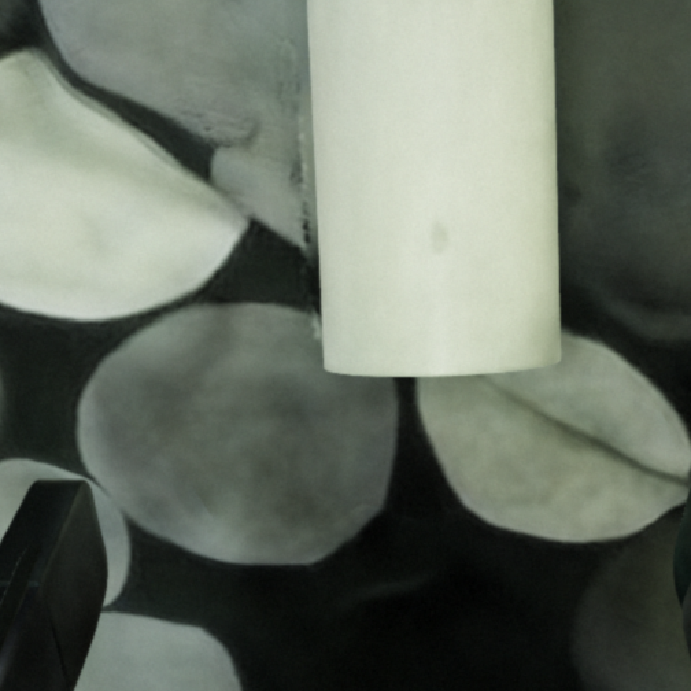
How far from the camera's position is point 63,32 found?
246 millimetres

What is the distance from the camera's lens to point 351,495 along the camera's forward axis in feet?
0.856

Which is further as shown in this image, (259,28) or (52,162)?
(259,28)

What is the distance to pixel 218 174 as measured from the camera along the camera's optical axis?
258 mm

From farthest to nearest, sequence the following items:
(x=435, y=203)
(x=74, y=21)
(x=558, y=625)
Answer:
(x=558, y=625) → (x=74, y=21) → (x=435, y=203)

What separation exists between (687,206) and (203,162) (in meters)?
0.129

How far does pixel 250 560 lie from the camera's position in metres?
0.258

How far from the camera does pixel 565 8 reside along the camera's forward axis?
25.5cm

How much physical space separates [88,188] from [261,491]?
0.093 meters

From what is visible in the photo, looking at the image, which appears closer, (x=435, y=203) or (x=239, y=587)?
(x=435, y=203)

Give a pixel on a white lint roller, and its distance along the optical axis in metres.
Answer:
(411, 226), 0.210 metres

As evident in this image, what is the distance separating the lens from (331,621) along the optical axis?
0.860 ft

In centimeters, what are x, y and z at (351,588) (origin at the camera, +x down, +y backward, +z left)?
(6.8, -25.8, -0.2)

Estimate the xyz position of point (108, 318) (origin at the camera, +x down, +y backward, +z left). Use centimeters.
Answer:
(-0.7, -25.2, 6.3)

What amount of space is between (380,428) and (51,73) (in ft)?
0.441

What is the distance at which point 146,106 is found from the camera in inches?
9.90

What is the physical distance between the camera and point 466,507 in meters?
0.261

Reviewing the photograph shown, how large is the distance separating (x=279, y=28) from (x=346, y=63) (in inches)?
2.54
